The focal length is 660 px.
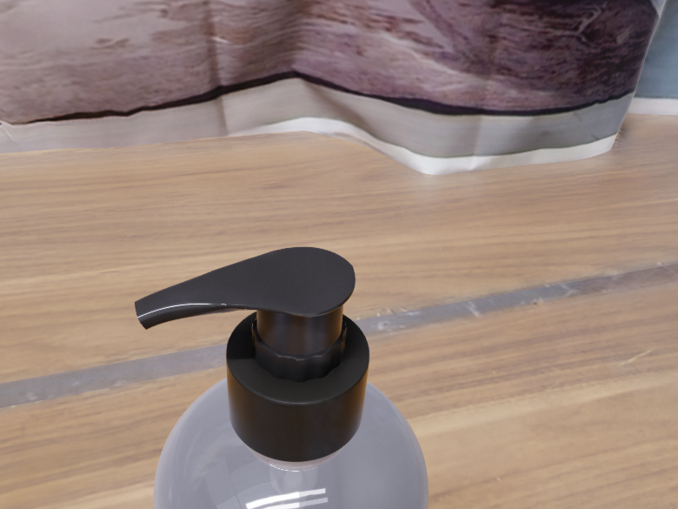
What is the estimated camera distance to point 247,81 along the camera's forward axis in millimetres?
577

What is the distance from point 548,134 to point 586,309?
19.4 centimetres

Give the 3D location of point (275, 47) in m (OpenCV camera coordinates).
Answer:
(-0.054, -0.176, 0.564)

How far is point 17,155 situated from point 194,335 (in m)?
0.267

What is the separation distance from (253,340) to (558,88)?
1.545ft

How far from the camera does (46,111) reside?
531 millimetres

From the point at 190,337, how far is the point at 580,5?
1.219 ft

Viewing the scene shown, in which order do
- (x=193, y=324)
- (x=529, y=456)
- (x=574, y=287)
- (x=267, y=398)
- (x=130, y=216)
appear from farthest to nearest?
(x=130, y=216) > (x=574, y=287) > (x=193, y=324) > (x=529, y=456) > (x=267, y=398)

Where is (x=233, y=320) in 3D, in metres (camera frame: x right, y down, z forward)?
(-0.064, 0.040, 0.399)

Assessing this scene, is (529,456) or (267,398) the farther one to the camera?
(529,456)

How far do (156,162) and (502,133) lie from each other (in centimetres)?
28.9

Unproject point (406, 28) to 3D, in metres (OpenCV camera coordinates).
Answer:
(0.052, -0.175, 0.515)

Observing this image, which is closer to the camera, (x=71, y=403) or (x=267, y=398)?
(x=267, y=398)

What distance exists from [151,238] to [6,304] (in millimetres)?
103

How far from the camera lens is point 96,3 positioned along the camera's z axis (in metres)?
0.491

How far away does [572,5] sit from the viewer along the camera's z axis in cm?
49.1

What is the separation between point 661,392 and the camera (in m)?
0.373

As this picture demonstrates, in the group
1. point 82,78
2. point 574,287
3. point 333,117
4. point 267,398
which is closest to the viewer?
point 267,398

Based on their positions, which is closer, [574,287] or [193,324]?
[193,324]

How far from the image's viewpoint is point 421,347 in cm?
39.0

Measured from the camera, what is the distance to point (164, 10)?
20.12 inches

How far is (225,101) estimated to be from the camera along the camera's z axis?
579 mm

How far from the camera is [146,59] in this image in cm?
52.5
